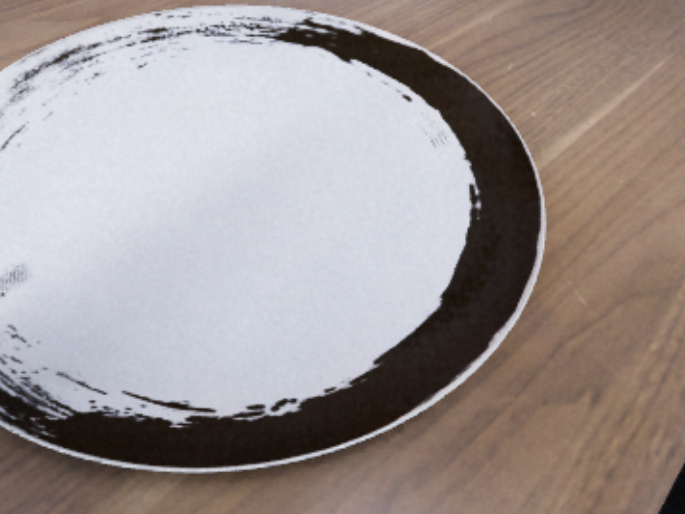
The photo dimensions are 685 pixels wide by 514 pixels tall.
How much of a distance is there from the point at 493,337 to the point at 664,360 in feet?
0.239

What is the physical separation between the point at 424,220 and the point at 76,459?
156 mm

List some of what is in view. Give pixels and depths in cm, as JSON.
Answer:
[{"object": "round plate", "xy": [152, 270], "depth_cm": 19.3}]

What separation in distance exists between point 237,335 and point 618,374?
5.52 inches

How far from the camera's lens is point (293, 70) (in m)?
0.281

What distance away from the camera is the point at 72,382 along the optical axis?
159mm

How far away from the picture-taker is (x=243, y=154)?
0.776ft

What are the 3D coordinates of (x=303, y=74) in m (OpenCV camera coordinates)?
(-0.022, -0.103, 0.280)

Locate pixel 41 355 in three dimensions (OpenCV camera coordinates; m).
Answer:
(-0.099, 0.032, 0.165)

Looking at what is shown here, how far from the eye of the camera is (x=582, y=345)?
0.189 m

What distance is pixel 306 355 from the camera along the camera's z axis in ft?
0.574

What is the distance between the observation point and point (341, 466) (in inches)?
6.17

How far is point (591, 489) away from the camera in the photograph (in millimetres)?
158

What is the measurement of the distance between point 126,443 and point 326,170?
0.465 feet

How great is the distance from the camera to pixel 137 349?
17.2 centimetres
